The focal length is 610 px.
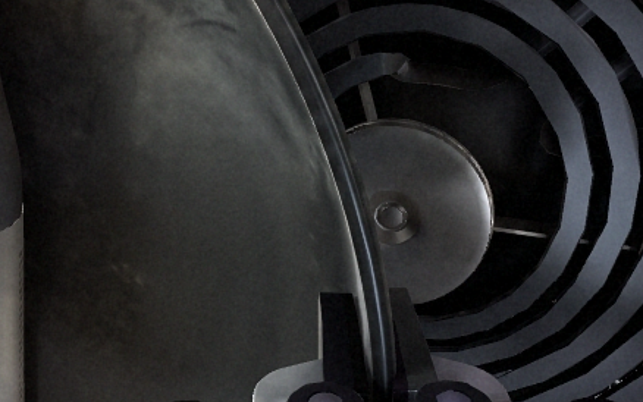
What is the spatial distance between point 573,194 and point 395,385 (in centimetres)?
10.5

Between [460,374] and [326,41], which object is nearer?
[460,374]

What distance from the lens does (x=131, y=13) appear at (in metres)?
0.15

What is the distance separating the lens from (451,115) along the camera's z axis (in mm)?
223

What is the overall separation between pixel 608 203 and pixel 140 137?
0.13m

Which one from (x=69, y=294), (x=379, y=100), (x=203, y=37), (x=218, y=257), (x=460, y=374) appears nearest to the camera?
(x=460, y=374)

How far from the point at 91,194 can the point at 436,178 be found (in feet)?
0.33

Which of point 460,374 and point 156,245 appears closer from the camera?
point 460,374

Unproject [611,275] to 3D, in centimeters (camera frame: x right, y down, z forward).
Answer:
(10.2, 2.6, 22.0)

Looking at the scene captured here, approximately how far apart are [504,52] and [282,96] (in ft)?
0.23

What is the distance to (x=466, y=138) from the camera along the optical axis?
22.5cm

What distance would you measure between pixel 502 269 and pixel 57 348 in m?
0.16

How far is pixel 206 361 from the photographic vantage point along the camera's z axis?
0.18 meters

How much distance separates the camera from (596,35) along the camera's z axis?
200 millimetres

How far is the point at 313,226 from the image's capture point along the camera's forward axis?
0.493 feet

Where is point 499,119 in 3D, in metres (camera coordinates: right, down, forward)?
(0.063, -0.029, 0.219)

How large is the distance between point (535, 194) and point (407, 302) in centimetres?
11.6

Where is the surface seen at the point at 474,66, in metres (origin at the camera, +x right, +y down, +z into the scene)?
(0.053, -0.046, 0.214)

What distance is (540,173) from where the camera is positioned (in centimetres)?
22.0

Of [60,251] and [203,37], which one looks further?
[60,251]

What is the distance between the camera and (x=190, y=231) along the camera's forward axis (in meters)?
0.17

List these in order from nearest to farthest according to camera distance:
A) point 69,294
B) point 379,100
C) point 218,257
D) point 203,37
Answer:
1. point 203,37
2. point 218,257
3. point 69,294
4. point 379,100

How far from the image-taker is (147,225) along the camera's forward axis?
0.564 ft
